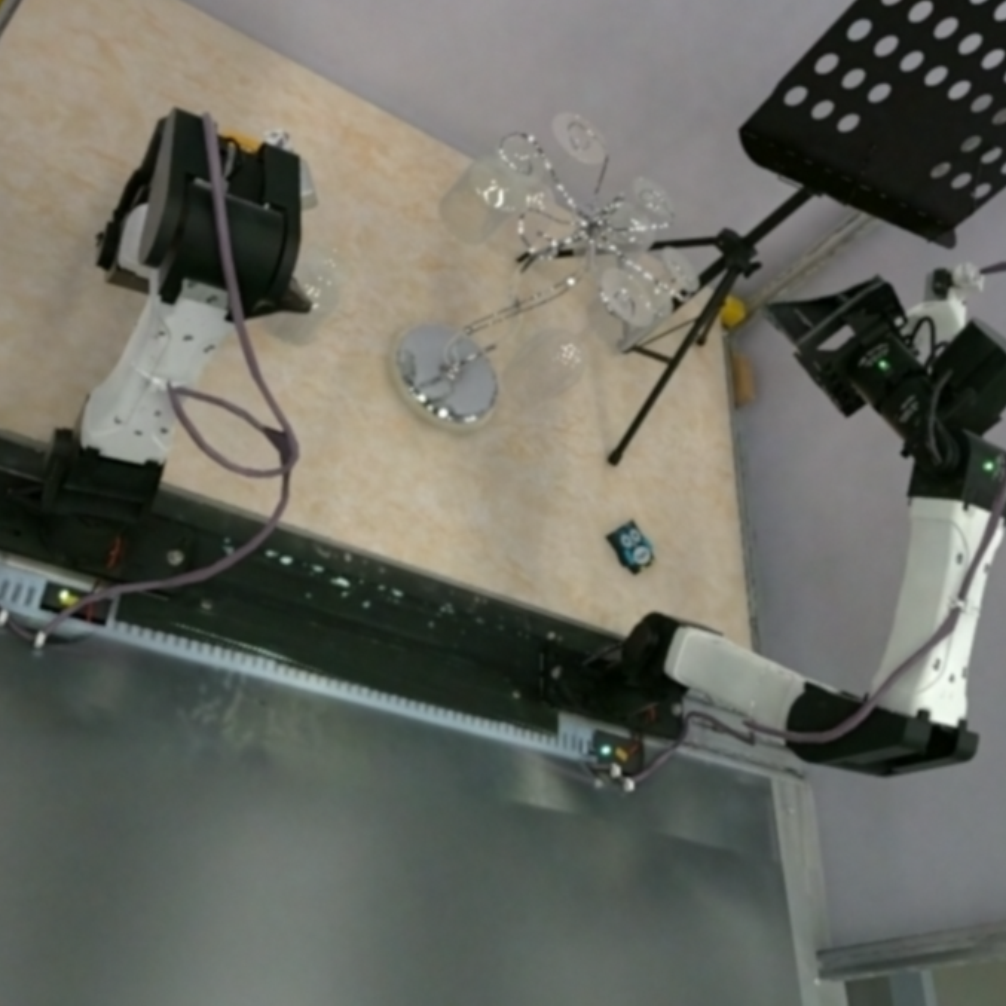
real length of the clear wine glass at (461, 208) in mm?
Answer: Maybe 128 millimeters.
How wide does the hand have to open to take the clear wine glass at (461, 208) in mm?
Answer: About 66 millimeters across.
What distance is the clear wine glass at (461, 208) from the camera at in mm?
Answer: Depth: 1052 millimeters.
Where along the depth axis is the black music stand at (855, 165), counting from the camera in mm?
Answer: Estimated at 1161 millimeters.
